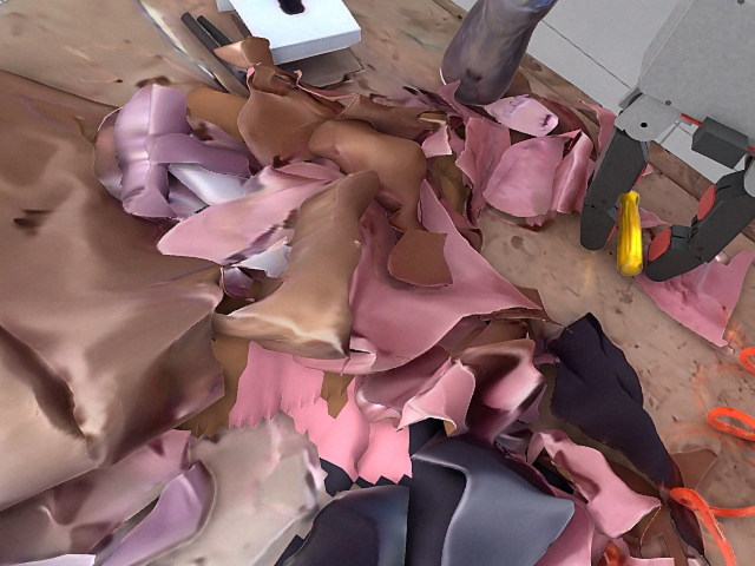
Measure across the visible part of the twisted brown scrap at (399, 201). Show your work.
Real size ≈ 18.0 cm
Opposite edges: (345, 117), (452, 283)
Apparent size = sqrt((452 - 345)^2 + (283 - 117)^2) = 197 px
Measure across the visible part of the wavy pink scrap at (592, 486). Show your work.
Real size ≈ 12.0 cm
Opposite edges: (531, 437), (646, 530)
Apparent size = sqrt((646 - 531)^2 + (530 - 437)^2) = 148 px
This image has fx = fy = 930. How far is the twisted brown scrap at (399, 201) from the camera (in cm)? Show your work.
Depth = focal length * real size / apparent size = 930 * 18.0 / 197 = 85.0 cm
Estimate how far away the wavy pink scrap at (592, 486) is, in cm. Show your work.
Depth = focal length * real size / apparent size = 930 * 12.0 / 148 = 75.4 cm
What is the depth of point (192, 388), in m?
0.689
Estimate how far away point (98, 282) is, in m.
0.666
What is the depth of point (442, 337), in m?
0.797
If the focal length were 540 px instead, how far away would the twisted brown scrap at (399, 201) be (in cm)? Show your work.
Depth = focal length * real size / apparent size = 540 * 18.0 / 197 = 49.3 cm
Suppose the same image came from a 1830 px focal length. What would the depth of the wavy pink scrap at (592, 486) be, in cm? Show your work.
Depth = focal length * real size / apparent size = 1830 * 12.0 / 148 = 148.4 cm
